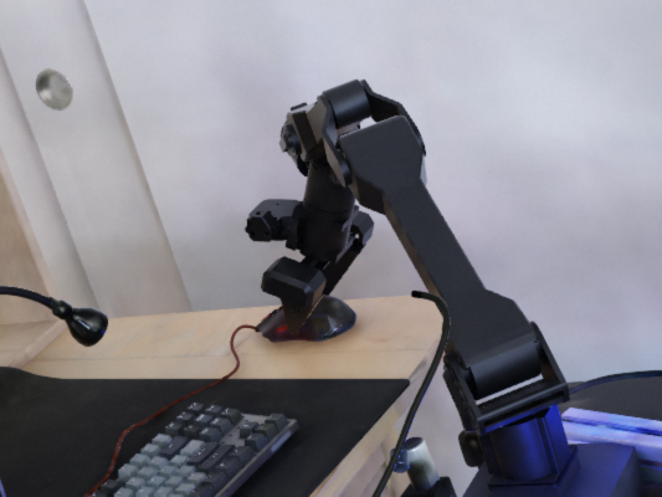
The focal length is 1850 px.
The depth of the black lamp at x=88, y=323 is 1.48 m.
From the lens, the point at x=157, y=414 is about 2.03 m away.
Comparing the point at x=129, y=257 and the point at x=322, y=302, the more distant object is the point at x=129, y=257.
